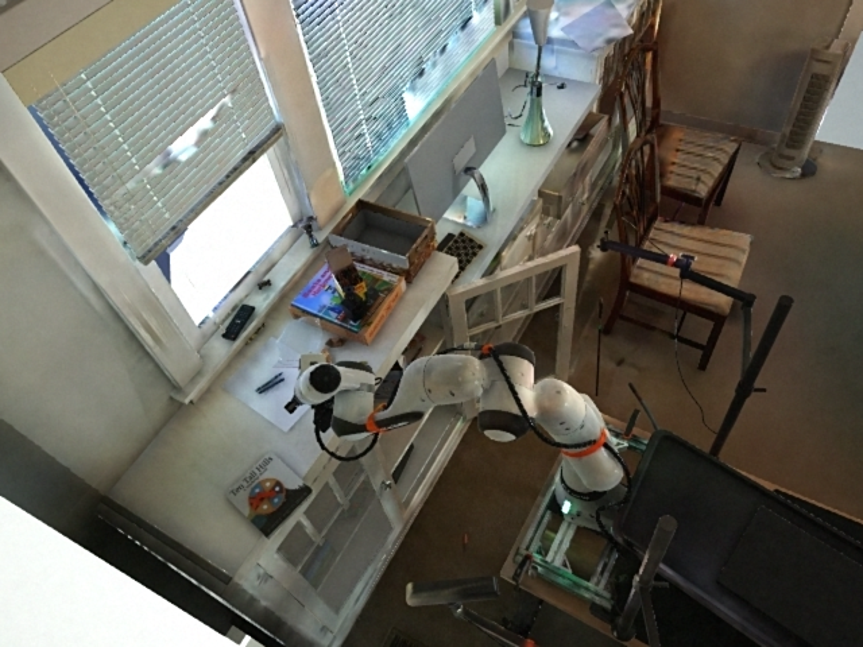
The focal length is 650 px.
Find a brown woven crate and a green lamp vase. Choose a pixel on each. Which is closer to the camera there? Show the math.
Brown woven crate: at (390, 240), depth ≈ 221.4 cm
Green lamp vase: at (531, 128), depth ≈ 271.5 cm
Depths: 221.4 < 271.5
Answer: brown woven crate
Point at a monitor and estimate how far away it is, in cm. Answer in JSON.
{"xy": [441, 165], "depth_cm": 232.0}
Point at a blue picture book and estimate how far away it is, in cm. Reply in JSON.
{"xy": [326, 294], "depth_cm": 202.3}
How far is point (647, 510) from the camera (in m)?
1.63
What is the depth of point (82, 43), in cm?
127.7
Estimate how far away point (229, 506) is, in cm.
169.8
